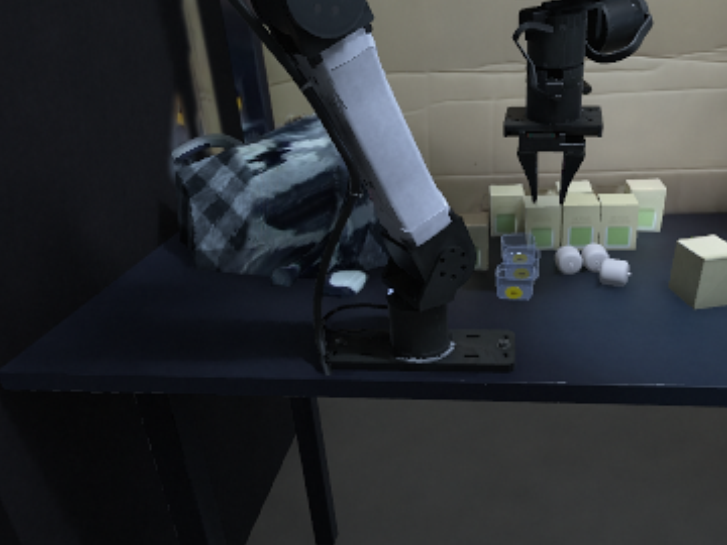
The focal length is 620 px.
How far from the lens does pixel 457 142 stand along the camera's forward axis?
1.007 meters

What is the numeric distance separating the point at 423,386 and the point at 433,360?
0.093 ft

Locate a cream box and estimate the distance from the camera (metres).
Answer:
[699, 265], 0.671 metres

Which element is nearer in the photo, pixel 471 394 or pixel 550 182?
pixel 471 394

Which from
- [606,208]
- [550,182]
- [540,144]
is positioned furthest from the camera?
[550,182]

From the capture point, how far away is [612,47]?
61.5cm

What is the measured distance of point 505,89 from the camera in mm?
959

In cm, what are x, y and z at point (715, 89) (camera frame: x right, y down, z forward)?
(52.0, -27.0, 88.2)

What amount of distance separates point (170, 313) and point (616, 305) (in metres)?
0.555

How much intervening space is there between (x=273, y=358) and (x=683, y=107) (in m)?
0.704

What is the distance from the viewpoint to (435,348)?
0.633 metres

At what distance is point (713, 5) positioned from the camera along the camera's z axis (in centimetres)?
84.0

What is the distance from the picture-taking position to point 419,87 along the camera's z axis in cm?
99.2

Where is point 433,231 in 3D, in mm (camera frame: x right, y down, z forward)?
(65, -39, 581)

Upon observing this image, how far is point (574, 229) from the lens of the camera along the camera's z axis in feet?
2.851

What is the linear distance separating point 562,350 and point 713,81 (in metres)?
0.527

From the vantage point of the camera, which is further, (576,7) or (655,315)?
(655,315)

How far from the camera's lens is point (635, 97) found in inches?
36.02
